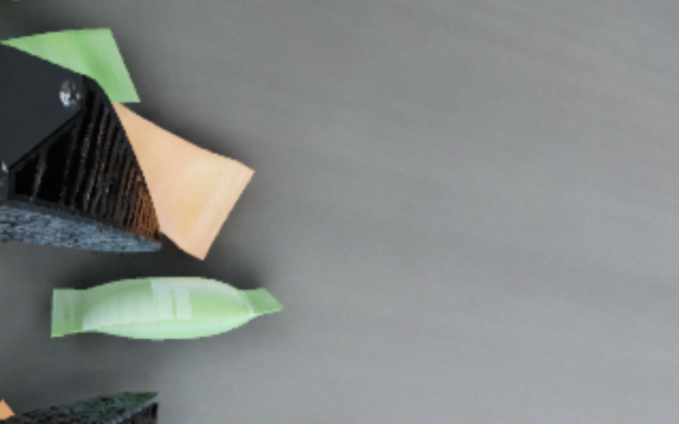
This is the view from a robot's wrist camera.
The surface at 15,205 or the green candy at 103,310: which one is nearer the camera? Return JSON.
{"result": "surface at 15,205"}
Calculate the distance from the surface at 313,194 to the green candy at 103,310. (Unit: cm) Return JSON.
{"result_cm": 6.0}
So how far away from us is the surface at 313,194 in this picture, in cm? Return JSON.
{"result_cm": 22.8}
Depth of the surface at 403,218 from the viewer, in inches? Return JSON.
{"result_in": 9.2}
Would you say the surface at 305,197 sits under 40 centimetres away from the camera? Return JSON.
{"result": true}
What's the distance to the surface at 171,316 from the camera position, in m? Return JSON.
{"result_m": 0.195}
